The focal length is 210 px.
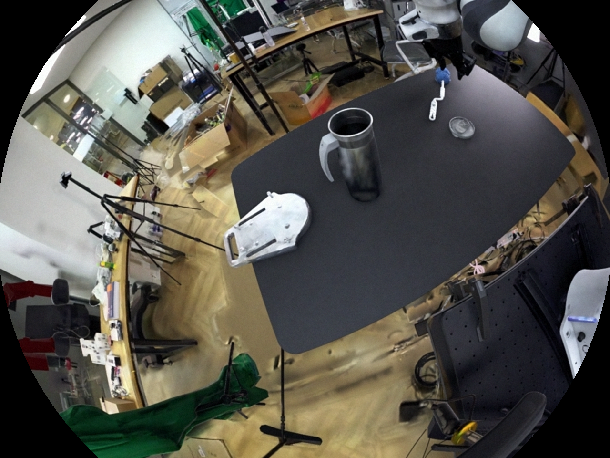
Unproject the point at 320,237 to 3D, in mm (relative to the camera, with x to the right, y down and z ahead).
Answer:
(38, 22, 536)

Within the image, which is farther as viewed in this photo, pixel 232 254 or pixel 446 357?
pixel 232 254

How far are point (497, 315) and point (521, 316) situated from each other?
0.200 ft

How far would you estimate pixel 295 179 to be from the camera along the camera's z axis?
0.64 metres

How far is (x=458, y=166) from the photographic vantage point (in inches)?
18.25

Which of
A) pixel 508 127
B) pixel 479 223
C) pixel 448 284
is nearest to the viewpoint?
pixel 448 284

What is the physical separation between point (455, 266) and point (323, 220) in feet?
1.15

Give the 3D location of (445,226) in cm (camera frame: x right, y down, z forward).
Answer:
(33.4, -0.6, 42.9)

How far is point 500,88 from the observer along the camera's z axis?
0.48 meters

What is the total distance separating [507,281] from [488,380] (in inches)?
7.35

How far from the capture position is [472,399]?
0.20 meters

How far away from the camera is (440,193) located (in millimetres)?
461

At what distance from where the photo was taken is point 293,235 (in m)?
0.54

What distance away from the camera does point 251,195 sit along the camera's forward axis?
0.68m

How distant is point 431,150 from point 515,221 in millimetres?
316

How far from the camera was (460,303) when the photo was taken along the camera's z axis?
29.6cm

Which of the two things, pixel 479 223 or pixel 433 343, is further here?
pixel 479 223

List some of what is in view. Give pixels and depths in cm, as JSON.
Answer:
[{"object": "tumbler lid", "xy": [457, 124], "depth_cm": 49.0}, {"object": "white plate", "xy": [279, 228], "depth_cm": 56.2}, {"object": "silver metal flask", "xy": [346, 139], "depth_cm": 34.2}]
